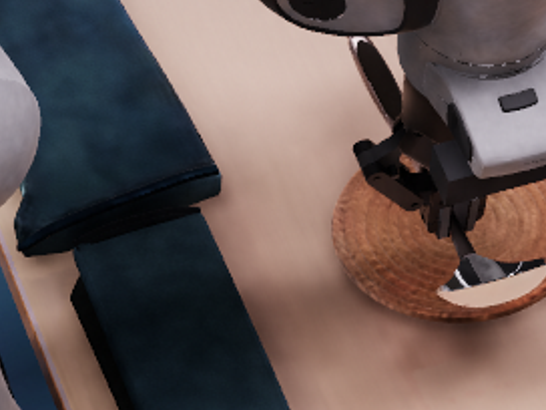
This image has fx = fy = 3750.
How long would a straight line from the point at 201,336 to the metal ladle at 488,290 be?
A) 0.28 meters
B) 0.18 meters
B)
I want to know how far the point at 255,300 is from the point at 306,284.
0.03 meters
what is distance between the point at 364,151 and the point at 31,318
A) 0.16 meters
B) 0.24 meters
B)
depth of the point at 255,300
A) 2.24 meters
B) 4.09 meters
A)
